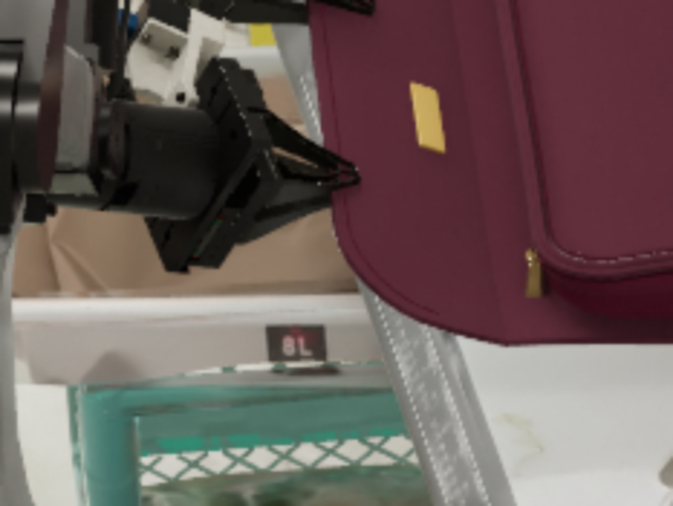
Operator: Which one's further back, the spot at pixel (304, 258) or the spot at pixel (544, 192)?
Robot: the spot at pixel (304, 258)
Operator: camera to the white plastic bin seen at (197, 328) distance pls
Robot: 3.01 m
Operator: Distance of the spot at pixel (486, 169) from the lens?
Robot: 2.73 m
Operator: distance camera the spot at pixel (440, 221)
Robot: 2.68 m
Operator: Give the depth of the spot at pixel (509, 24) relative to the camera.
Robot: 2.78 m
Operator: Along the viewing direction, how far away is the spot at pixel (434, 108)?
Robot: 2.75 m
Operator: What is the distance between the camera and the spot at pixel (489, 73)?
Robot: 2.79 m
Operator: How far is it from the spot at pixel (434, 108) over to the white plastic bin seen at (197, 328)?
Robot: 0.32 m
